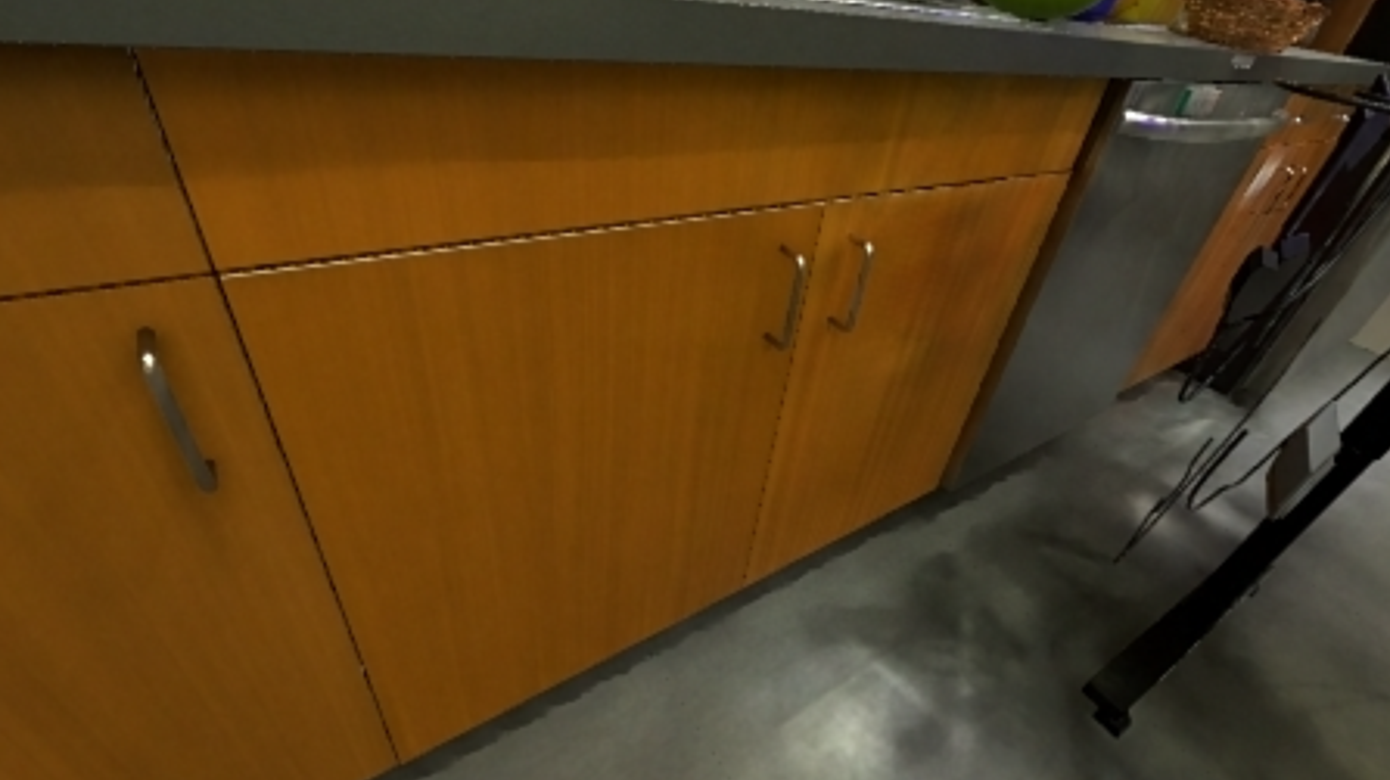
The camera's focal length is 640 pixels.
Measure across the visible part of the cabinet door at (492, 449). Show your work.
Real size ≈ 43.8 cm
Endpoints: (308, 518), (795, 337)
Size in pixels = sqrt((795 - 308)^2 + (518 - 337)^2) = 520 px
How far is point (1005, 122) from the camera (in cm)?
71.4
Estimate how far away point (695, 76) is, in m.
0.465
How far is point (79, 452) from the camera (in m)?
0.370
